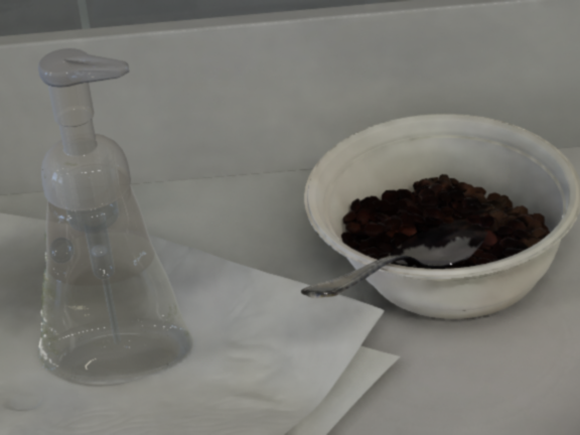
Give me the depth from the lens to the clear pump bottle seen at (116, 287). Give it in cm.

About 78.0cm

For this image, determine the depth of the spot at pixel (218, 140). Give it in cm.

About 96.0cm

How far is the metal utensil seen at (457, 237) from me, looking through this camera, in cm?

About 85.4cm

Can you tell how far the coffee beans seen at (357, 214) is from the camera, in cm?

About 87.2cm

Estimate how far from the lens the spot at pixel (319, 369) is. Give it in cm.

About 79.6cm

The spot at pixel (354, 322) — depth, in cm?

About 80.8cm

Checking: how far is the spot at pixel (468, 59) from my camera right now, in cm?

About 93.2cm

